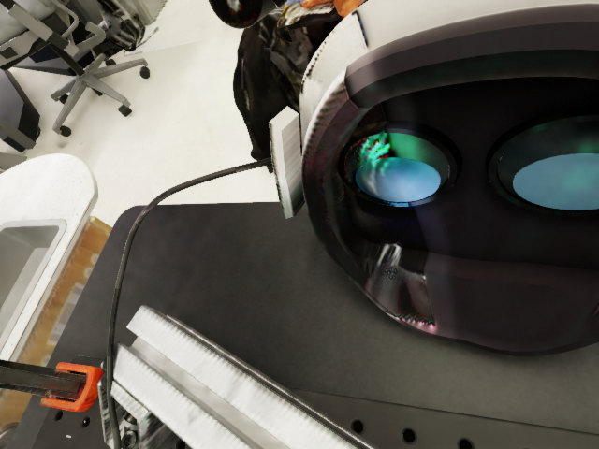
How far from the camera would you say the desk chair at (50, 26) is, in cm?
152.0 centimeters
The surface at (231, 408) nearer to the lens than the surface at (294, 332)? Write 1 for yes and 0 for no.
1
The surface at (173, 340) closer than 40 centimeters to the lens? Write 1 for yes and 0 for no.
1
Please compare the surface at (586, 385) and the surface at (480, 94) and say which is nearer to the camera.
The surface at (480, 94)
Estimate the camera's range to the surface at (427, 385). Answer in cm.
18.2 centimeters
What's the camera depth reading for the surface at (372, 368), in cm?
19.5 centimeters
